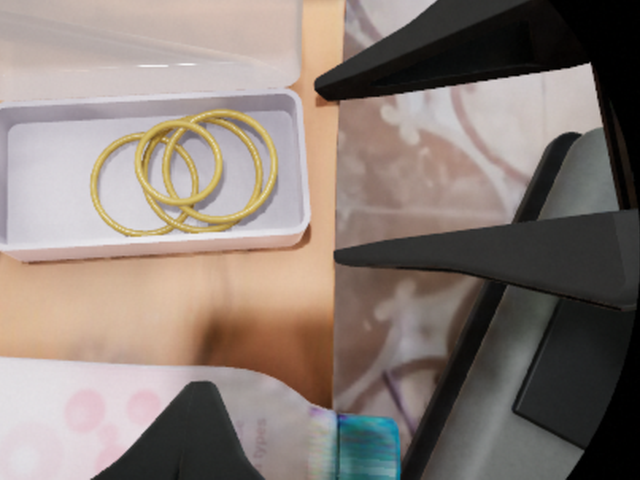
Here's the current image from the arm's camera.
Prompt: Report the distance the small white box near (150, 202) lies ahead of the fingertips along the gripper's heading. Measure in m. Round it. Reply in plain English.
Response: In the pointing direction, the distance still to close between the jaws and the small white box near (150, 202) is 0.10 metres.

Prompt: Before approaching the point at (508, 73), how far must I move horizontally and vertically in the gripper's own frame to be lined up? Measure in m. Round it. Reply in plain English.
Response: In the gripper's frame, pointing the fingers straight at the point at (508, 73) calls for a shift of 0.08 metres right and 0.02 metres up.

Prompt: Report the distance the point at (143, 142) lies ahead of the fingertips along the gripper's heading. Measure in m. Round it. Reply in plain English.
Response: In the pointing direction, the distance still to close between the jaws and the point at (143, 142) is 0.10 metres.

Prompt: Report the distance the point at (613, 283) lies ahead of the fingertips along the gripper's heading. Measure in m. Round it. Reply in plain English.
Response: In the pointing direction, the distance still to close between the jaws and the point at (613, 283) is 0.04 metres.

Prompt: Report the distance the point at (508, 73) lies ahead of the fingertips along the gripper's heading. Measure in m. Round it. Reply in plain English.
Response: In the pointing direction, the distance still to close between the jaws and the point at (508, 73) is 0.13 metres.

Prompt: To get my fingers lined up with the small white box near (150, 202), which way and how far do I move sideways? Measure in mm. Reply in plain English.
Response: The left-right offset of the small white box near (150, 202) with respect to the end effector is 20 millimetres left.

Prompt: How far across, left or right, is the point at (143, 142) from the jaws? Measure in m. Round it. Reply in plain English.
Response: The side offset from the fingertips to the point at (143, 142) works out to 0.02 metres left.

